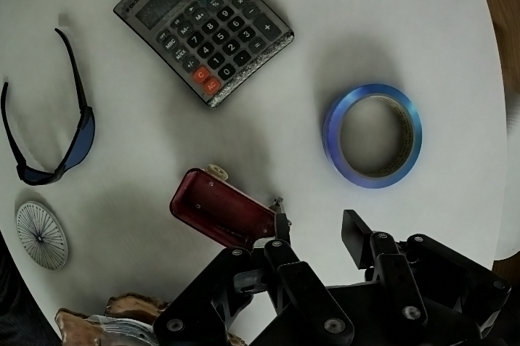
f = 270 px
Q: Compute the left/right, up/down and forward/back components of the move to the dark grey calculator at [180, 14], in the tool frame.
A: Shift 107 millimetres left, 161 millimetres up and 84 millimetres forward.
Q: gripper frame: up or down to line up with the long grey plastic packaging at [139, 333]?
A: To aim directly at the long grey plastic packaging at [139, 333], the end effector must shift, in its own frame, down.
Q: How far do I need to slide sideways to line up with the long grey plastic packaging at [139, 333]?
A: From here, 184 millimetres left.
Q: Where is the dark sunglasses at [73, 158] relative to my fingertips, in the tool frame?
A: In the end effector's frame, the offset from the fingertips to the dark sunglasses at [73, 158] is 219 millimetres left, 35 millimetres up and 63 millimetres forward.
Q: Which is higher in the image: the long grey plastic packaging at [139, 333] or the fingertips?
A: The fingertips are higher in the image.
